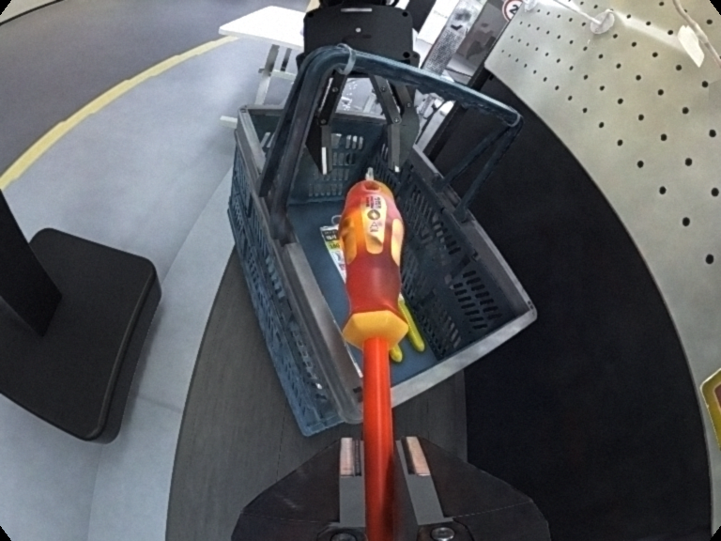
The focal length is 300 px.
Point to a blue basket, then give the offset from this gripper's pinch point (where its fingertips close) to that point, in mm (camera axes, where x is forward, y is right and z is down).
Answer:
(282,224), offset (116, -54, -87)

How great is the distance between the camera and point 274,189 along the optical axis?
21.2cm

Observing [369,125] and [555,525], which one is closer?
[555,525]

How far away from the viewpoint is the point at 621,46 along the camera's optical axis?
5.62 inches

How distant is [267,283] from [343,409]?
136mm

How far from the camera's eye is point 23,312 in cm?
41.1

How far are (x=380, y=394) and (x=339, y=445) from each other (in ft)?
0.075

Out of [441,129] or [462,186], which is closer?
[462,186]

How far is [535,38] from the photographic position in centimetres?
26.4

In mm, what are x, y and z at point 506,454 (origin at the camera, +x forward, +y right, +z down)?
(247, 149, 188)

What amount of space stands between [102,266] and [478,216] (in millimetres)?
1004

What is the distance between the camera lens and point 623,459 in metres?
0.133

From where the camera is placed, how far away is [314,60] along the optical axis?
0.121 metres

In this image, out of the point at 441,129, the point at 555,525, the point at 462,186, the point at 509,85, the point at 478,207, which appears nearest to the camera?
the point at 555,525

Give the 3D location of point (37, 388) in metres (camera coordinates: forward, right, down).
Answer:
(0.423, -0.846, 0.308)

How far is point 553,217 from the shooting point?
28.9 centimetres

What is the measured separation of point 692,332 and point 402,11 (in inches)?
10.96

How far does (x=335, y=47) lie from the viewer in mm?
124
